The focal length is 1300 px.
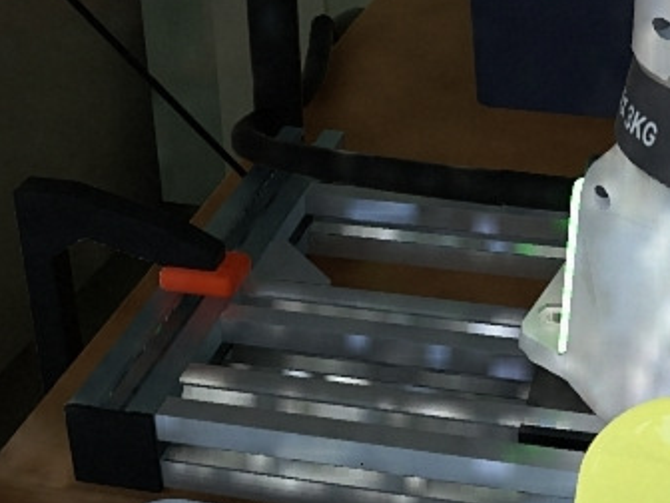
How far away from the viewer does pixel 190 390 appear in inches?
21.59

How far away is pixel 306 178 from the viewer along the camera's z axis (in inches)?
27.47

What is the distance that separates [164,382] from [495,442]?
0.456 feet

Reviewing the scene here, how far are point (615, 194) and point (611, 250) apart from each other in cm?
2.2

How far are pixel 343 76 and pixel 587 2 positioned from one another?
0.193 metres

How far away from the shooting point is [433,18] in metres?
1.018

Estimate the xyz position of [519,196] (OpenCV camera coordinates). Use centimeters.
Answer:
(8.3, -2.5, 58.6)

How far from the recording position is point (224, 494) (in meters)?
0.534

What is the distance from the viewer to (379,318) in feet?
1.938

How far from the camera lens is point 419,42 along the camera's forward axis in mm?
973

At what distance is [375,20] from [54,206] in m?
0.471

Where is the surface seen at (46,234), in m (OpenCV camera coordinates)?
(-0.132, -0.008, 0.612)

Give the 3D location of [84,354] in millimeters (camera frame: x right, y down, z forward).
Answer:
(-118, 48, 630)

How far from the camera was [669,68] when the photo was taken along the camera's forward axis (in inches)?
17.27

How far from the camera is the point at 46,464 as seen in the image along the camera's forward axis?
0.560m

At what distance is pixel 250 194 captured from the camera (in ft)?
2.244

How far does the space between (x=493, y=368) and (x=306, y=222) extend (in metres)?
0.193

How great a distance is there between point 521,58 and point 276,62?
0.170 metres
